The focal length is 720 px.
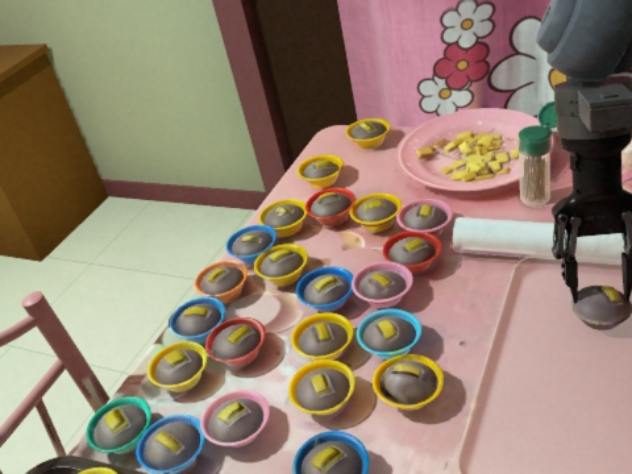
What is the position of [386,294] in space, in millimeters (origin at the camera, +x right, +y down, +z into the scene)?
(88, 72, 907)

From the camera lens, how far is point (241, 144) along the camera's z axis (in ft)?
7.969

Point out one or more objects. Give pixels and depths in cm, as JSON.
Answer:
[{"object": "gray food", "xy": [416, 245], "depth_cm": 95.7}, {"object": "white plastic wrap roll", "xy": [510, 237], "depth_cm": 92.7}, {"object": "pink plate", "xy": [462, 120], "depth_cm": 122.8}, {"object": "gray cake", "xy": [599, 304], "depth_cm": 80.8}, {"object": "red container", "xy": [332, 213], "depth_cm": 106.9}, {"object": "yellow container", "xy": [335, 319], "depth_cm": 89.4}]

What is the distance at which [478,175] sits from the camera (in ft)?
3.643

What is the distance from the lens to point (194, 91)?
2.369 m

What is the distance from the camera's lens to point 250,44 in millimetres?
2049

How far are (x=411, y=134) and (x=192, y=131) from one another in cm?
141.2

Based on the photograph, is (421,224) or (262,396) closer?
(262,396)

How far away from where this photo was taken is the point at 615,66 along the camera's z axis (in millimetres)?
714

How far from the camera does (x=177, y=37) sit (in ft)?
7.416

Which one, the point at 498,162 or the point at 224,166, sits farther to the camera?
the point at 224,166

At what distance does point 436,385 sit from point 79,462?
1.306ft

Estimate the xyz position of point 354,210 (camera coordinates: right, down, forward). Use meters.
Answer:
(0.057, -0.040, 1.070)

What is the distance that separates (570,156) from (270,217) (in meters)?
0.463

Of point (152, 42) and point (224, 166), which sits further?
point (224, 166)

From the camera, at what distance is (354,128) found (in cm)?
125.8

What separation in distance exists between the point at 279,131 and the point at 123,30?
2.052 feet

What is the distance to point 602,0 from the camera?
2.277 feet
